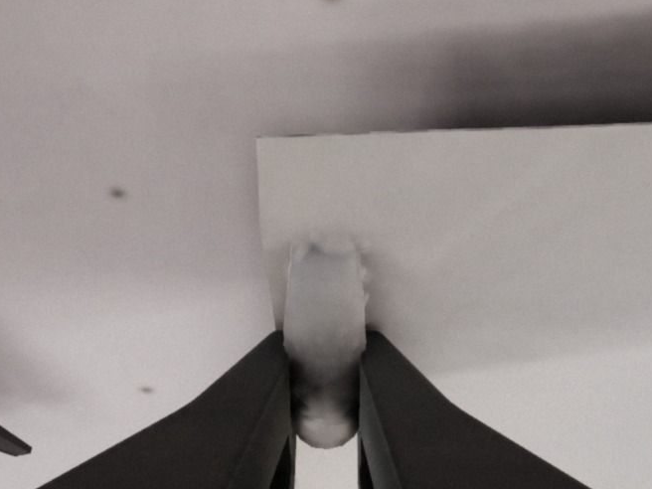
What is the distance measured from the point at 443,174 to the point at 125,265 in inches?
2.38

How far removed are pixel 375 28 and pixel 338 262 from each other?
2.7 cm

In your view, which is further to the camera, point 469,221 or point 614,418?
point 614,418

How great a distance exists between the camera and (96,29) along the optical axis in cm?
9.6

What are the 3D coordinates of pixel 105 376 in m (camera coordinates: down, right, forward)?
(0.024, -0.040, 0.153)

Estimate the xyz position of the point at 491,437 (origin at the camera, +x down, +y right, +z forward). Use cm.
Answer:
(1.6, 1.3, 6.7)

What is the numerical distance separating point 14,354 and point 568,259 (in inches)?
3.94

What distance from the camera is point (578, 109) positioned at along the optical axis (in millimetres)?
102

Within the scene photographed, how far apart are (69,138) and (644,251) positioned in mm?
73

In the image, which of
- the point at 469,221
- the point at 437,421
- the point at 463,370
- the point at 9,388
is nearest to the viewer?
the point at 437,421

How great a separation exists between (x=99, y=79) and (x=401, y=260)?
0.043 metres

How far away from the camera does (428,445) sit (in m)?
0.065

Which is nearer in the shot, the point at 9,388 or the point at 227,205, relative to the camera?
the point at 227,205

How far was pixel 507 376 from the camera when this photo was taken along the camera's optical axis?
11.5 cm

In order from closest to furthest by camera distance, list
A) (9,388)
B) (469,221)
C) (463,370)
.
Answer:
(469,221) → (463,370) → (9,388)

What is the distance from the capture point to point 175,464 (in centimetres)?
6.2

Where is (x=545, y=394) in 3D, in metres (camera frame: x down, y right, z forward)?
(0.021, 0.031, 0.118)

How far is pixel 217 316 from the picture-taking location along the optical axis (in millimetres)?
138

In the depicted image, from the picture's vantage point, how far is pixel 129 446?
0.065 m

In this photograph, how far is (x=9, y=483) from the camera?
189 mm

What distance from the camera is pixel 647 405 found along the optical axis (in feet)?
0.389
